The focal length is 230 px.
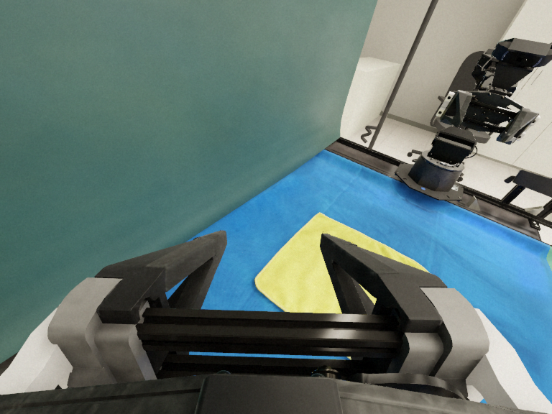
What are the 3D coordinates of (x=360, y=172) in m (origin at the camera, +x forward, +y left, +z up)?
(0.807, -0.301, 0.124)

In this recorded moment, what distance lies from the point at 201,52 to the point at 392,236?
569 mm

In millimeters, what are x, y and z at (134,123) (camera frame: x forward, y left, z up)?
(306, 191, 113)

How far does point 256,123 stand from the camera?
520 millimetres

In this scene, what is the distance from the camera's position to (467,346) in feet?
0.22

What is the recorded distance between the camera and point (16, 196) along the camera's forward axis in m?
0.25

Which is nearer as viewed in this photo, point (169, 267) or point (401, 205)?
point (169, 267)

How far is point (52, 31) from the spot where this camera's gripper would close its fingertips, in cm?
28.1

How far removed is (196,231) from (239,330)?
0.45 metres

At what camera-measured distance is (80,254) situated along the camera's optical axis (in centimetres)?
32.8

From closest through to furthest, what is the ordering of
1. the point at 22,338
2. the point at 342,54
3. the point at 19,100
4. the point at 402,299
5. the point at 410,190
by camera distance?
the point at 402,299
the point at 19,100
the point at 22,338
the point at 342,54
the point at 410,190

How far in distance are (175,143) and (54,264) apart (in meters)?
0.23

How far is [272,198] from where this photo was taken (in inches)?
25.17

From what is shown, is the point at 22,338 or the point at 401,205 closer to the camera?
the point at 22,338

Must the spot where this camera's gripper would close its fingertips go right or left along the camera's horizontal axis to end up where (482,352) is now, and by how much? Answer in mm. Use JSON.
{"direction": "right", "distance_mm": 64}

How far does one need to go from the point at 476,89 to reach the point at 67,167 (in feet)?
3.40

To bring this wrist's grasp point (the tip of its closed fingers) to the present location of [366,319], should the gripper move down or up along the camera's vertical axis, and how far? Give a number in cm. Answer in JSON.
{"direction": "down", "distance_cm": 2.0}

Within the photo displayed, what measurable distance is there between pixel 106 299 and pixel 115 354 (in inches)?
0.71

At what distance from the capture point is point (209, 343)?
79 millimetres

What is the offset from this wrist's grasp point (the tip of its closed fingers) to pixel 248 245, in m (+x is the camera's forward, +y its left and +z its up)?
(0.342, 0.060, -0.065)

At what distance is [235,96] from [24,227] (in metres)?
0.36

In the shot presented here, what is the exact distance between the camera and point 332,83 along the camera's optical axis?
73.5cm

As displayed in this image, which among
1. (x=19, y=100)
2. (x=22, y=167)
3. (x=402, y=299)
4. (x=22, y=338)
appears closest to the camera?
(x=402, y=299)

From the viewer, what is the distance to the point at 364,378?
2.58 inches

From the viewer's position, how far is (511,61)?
42.5cm

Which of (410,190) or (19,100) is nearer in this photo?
(19,100)

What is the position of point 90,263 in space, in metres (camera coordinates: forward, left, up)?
(0.343, 0.280, -0.085)
